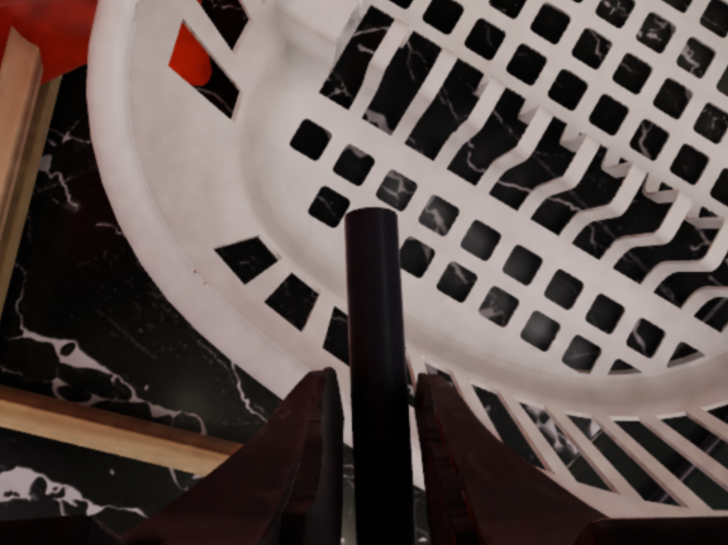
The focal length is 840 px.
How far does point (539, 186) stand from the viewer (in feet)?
1.180

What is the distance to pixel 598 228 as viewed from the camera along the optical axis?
0.389 meters

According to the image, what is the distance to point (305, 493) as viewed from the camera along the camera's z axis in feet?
0.305

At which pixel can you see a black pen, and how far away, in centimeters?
(369, 269), 14.9 centimeters

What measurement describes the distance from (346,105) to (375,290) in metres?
0.247

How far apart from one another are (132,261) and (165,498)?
0.107 m

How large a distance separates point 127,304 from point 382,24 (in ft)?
0.562

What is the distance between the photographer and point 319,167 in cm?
37.1

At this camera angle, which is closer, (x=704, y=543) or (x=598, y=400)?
(x=704, y=543)

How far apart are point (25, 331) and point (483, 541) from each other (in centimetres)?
33.7

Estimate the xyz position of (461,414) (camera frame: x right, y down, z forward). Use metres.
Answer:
(0.014, 0.020, 0.121)

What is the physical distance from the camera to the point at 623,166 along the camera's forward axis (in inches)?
13.46

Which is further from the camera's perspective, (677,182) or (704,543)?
(677,182)

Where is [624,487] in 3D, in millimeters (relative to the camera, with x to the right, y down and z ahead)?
(83, 68, 266)

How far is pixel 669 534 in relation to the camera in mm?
33

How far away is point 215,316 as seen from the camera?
21.4 centimetres

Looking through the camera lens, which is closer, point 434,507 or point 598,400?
point 434,507

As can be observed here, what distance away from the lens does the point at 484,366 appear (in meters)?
0.375
